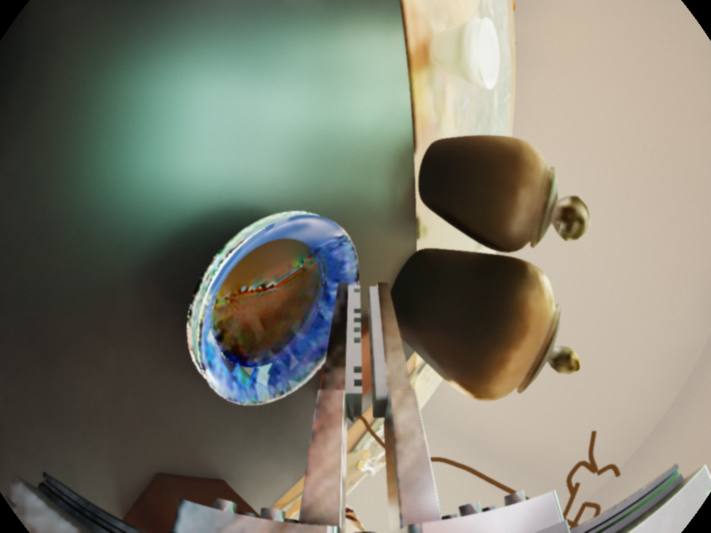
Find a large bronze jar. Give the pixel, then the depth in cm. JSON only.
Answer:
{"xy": [478, 299], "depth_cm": 19.2}

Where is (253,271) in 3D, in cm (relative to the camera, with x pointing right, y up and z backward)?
(-3.8, -0.2, -10.5)

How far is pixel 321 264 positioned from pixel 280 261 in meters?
0.026

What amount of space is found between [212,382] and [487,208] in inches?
7.14

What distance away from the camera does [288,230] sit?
0.351ft

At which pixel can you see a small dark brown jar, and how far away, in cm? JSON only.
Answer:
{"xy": [455, 180], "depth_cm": 18.8}

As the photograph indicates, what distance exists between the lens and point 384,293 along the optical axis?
0.309 ft

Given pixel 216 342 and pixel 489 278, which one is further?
pixel 489 278

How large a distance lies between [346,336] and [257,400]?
0.210ft

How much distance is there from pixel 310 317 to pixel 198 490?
5.37 inches

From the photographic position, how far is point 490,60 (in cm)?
16.9

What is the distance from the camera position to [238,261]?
0.321 ft

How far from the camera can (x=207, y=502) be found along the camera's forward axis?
0.382 feet

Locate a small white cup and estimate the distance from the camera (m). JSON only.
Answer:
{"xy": [480, 57], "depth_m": 0.170}

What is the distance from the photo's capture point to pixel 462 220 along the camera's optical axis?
0.652 ft

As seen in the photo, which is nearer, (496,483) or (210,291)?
(210,291)

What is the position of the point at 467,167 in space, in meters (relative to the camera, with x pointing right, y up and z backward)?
(0.077, 0.068, -0.180)

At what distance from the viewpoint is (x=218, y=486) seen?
0.143 meters

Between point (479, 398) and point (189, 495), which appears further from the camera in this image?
point (479, 398)

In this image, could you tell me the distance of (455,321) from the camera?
0.650 ft

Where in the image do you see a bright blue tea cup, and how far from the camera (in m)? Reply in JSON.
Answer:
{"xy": [292, 278], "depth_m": 0.123}
